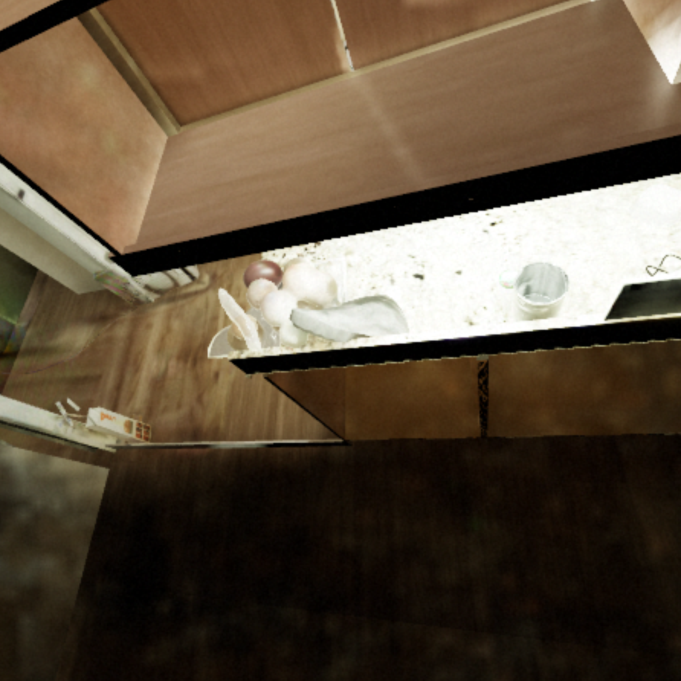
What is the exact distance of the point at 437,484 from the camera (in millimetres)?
1737

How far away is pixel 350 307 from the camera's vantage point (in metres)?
1.010

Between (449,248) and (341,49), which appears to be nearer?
(341,49)

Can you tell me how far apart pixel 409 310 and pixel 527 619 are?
3.795 feet

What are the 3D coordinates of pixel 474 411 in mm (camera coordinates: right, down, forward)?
(494, 264, 1697)

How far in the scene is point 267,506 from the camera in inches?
73.82

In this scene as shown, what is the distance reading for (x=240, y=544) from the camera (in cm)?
184.0

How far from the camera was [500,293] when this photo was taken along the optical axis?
95.2 centimetres

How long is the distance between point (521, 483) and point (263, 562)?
3.475 ft

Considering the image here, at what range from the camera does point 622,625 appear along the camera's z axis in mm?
1448

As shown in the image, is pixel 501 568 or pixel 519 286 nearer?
pixel 519 286

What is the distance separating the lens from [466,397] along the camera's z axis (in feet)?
5.659

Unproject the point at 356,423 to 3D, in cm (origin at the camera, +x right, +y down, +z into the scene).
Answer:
(5.4, 33.9, 179.8)

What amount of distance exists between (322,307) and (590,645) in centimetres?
135.0

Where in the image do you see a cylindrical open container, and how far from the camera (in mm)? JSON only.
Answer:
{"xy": [533, 292], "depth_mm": 949}

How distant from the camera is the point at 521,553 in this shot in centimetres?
158.3

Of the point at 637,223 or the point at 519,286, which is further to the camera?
the point at 637,223

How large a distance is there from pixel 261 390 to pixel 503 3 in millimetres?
1797
